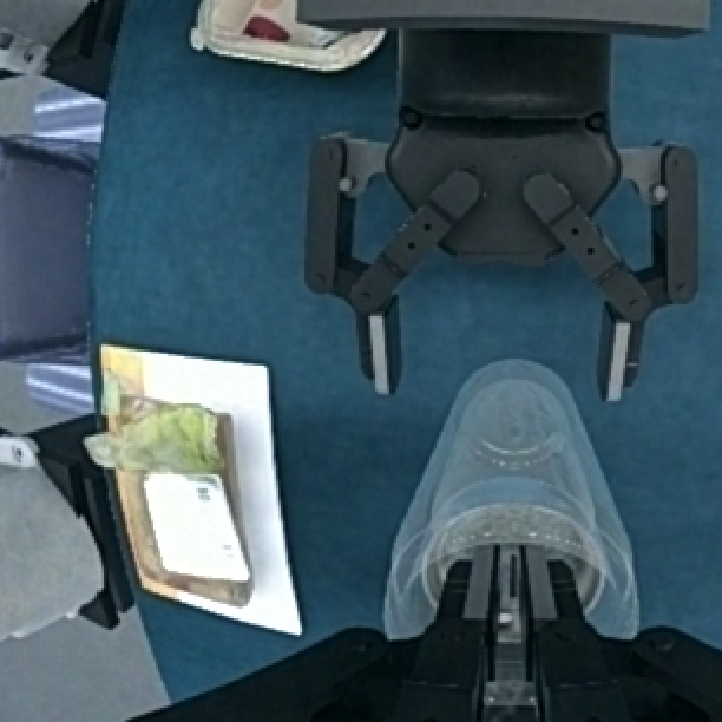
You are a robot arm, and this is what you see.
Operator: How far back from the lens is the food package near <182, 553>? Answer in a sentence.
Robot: From the viewpoint of this photo, the food package near <182, 553> is 35.1 centimetres away.
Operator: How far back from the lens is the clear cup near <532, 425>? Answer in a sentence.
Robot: From the viewpoint of this photo, the clear cup near <532, 425> is 16.9 centimetres away.
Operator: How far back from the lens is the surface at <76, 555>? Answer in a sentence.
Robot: From the viewpoint of this photo, the surface at <76, 555> is 40.4 centimetres away.
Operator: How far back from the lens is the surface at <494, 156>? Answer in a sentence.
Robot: From the viewpoint of this photo, the surface at <494, 156> is 16.0 centimetres away.
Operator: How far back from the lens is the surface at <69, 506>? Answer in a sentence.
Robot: From the viewpoint of this photo, the surface at <69, 506> is 41.6 centimetres away.
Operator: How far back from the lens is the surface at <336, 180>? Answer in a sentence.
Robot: From the viewpoint of this photo, the surface at <336, 180> is 17.8 centimetres away.
